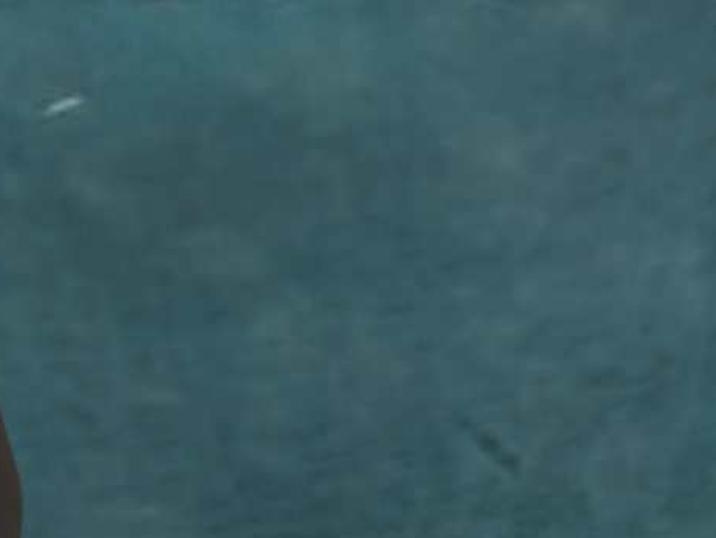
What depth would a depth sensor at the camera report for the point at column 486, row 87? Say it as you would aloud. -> four hundred two millimetres
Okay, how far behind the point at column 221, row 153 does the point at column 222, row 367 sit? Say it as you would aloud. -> sixty-five millimetres
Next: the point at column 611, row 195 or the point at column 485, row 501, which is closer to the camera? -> the point at column 611, row 195
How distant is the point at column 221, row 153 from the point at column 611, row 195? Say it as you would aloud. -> one hundred thirty-two millimetres
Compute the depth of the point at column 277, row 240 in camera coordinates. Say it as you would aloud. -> four hundred forty-four millimetres
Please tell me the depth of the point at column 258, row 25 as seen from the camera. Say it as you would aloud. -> three hundred eighty-nine millimetres
